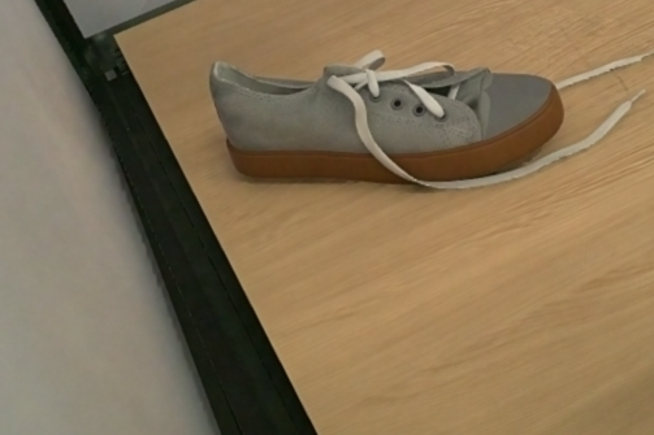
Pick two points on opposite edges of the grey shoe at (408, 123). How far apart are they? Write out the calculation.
Real size ≈ 24.4 cm
Edges: (221, 122), (561, 124)
Size in the image = √((561 − 221)² + (124 − 122)²) = 340 px
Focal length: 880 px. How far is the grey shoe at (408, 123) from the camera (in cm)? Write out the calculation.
Depth = focal length × real size / size in the image = 880 × 24.4 / 340 = 63.2 cm
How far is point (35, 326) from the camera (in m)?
0.289
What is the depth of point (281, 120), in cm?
62.4
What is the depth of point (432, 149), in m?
0.606
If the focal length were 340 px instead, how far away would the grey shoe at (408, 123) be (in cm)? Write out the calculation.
Depth = focal length × real size / size in the image = 340 × 24.4 / 340 = 24.4 cm
